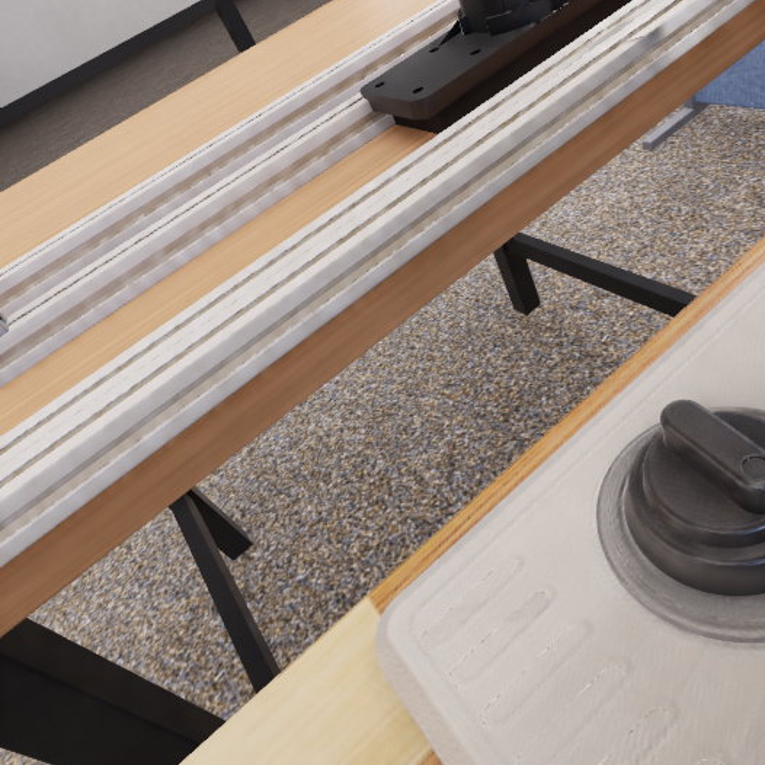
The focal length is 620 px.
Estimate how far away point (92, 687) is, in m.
0.29
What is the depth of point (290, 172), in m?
0.34
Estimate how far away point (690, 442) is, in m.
0.10
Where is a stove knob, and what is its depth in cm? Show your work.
Position in the image: (754, 535)
Endpoints: (709, 593), (753, 416)
Span in the image = sqrt((753 - 709)^2 + (593 - 416)^2) = 182 px
Real span: about 3.2 cm
Distance from the camera = focal length * real span / span in the image = 620 * 3.2 / 182 = 10.9 cm
